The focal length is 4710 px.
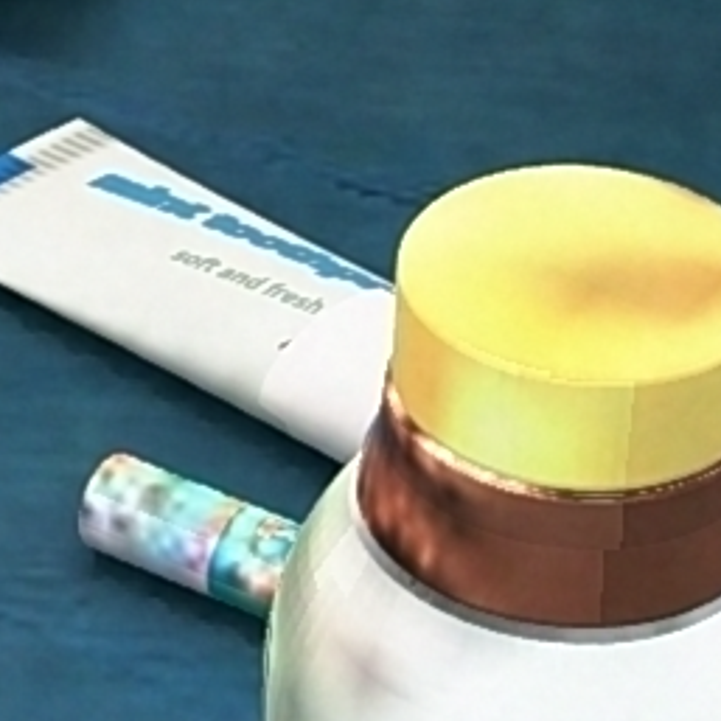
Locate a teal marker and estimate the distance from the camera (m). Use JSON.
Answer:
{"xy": [197, 520], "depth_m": 0.780}

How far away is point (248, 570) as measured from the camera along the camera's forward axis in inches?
30.53

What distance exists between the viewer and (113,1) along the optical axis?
944mm

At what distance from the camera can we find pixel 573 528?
1.631 feet

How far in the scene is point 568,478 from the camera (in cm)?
49.4

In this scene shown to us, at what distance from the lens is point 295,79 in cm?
92.4

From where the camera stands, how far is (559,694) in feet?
1.65

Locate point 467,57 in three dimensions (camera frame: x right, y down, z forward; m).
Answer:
(0.021, -0.060, 0.934)

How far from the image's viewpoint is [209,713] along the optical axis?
765 millimetres

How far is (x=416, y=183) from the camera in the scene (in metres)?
0.90

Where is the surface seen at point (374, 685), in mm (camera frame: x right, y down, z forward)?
(2, 35, 509)

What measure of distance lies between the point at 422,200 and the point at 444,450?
392 mm
